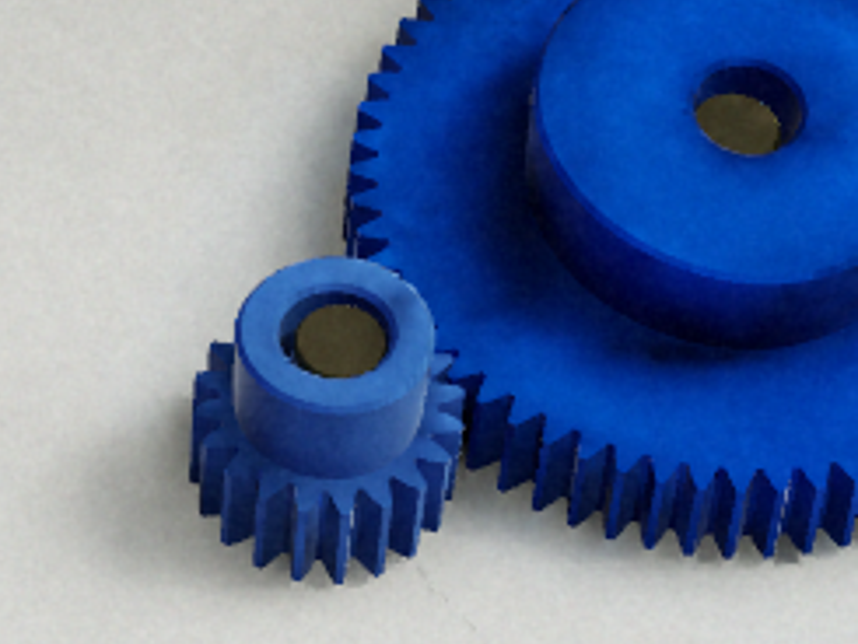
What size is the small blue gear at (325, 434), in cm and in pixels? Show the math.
True size ≈ 2.5 cm
Endpoints: (316, 559), (339, 255)
Size in the image = √((339 - 316)² + (559 - 255)²) = 305 px
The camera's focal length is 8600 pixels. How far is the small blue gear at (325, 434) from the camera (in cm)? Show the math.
Depth = focal length × true size / size in the image = 8600 × 2.5 / 305 = 70.5 cm
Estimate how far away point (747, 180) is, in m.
0.695
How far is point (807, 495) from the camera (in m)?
0.692
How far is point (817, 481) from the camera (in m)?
0.690
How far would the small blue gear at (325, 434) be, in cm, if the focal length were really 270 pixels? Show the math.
Depth = focal length × true size / size in the image = 270 × 2.5 / 305 = 2.2 cm
